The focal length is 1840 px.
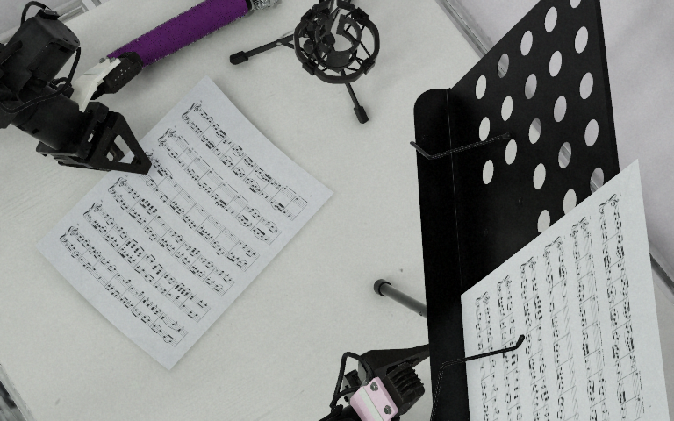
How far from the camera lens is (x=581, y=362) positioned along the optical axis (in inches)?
56.78

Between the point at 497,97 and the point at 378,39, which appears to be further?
the point at 378,39

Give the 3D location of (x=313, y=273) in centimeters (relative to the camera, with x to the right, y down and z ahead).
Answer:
(-2.7, 7.3, 213.6)

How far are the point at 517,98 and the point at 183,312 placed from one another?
2.073ft

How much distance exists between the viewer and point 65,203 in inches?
84.28

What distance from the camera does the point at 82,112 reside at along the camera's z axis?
203.8 centimetres

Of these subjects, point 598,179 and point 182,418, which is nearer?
point 182,418

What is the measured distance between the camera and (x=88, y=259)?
2.087m

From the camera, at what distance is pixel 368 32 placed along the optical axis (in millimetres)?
2282

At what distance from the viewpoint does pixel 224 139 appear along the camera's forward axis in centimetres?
217.7

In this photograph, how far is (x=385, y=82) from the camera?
2254mm

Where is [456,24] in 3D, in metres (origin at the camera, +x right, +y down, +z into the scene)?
(0.152, -0.236, 2.323)

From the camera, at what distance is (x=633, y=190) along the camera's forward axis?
1405 millimetres

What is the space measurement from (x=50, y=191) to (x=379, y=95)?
417 millimetres

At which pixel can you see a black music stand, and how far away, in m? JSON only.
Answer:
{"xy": [461, 215], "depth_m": 1.676}

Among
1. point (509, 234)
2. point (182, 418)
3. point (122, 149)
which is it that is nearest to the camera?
point (509, 234)

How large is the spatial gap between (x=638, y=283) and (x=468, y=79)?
37.9 centimetres

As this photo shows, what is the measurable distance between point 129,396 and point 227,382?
0.111 metres

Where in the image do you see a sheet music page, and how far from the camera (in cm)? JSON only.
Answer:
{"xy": [167, 257], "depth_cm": 211.9}

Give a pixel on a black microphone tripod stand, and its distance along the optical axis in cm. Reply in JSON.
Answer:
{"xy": [323, 32], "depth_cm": 206.9}
